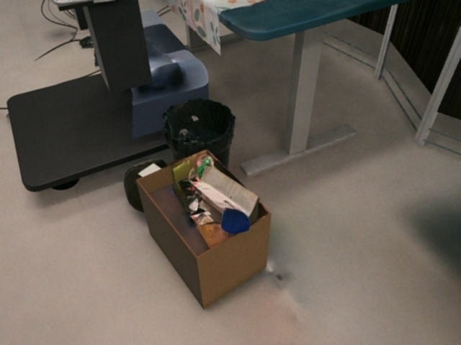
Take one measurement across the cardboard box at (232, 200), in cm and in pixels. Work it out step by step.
True span ≈ 19.3 cm
Edges: (201, 179), (257, 216)
Span in pixels = √((257 - 201)² + (216 - 179)²) = 67 px
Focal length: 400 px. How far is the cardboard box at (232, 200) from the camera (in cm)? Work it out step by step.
Distance = focal length · true span / span in pixels = 400 · 19.3 / 67 = 115.2 cm
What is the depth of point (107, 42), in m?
1.158
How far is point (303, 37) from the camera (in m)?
1.235
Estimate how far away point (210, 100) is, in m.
1.420
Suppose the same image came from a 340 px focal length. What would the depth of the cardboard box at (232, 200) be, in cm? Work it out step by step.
Distance = focal length · true span / span in pixels = 340 · 19.3 / 67 = 97.9 cm
